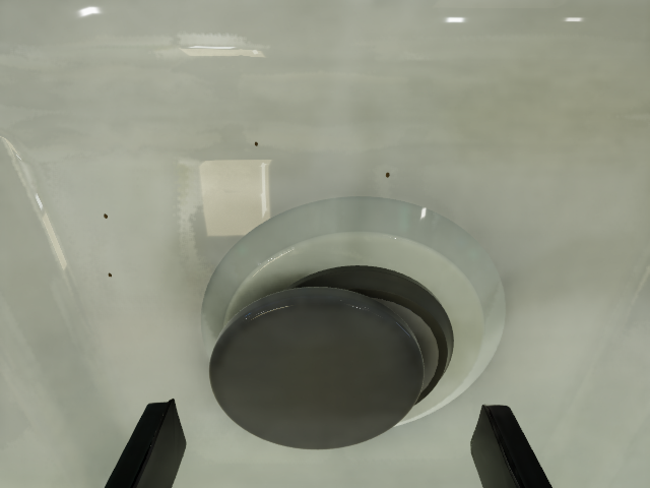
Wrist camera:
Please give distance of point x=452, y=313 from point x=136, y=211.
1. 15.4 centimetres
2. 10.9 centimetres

2

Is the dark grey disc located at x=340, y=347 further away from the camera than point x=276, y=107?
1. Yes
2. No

1

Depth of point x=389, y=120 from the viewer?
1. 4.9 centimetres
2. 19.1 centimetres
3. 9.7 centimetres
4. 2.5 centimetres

3

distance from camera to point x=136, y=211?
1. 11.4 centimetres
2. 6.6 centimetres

1

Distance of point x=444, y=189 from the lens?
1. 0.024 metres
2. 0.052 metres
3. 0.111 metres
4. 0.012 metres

3

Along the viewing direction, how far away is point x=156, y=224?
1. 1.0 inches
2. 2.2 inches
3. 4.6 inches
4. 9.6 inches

3

